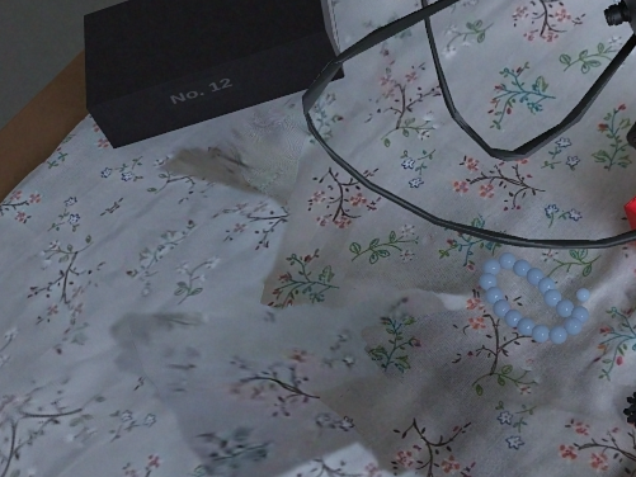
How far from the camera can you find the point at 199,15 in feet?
3.671

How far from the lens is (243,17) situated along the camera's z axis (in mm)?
1104

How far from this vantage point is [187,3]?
113.1 cm

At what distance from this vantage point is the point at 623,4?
2.254ft

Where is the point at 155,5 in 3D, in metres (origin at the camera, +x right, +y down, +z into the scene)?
(-0.122, -0.175, 1.141)

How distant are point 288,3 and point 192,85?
0.092m

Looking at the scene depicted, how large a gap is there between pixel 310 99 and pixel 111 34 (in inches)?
17.95

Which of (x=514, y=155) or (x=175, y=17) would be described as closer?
(x=514, y=155)

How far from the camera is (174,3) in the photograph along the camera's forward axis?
3.726 ft

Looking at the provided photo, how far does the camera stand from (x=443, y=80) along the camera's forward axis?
0.738 meters

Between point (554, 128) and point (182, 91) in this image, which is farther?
point (182, 91)

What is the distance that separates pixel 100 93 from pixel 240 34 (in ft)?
0.365

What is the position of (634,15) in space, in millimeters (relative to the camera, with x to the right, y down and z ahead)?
(144, -101, 681)

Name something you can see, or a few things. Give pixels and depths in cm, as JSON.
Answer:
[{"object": "black box", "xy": [164, 64], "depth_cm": 110.3}, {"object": "light blue bead bracelet", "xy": [541, 331], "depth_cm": 90.7}]

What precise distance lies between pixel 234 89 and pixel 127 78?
0.257ft

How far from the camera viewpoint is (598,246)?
2.428 feet

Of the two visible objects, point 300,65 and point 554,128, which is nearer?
point 554,128

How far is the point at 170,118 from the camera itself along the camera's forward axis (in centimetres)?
112.4
